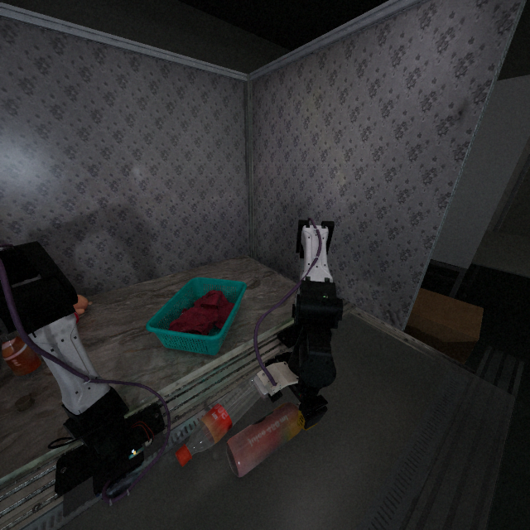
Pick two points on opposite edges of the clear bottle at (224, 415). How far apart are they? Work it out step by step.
Actual size ≈ 6.0 cm
Opposite edges: (214, 405), (233, 424)
Size in the image = √((233 - 214)² + (424 - 405)²) = 27 px
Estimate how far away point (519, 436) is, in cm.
119.7
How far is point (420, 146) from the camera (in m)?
0.65
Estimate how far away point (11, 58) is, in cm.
68.3
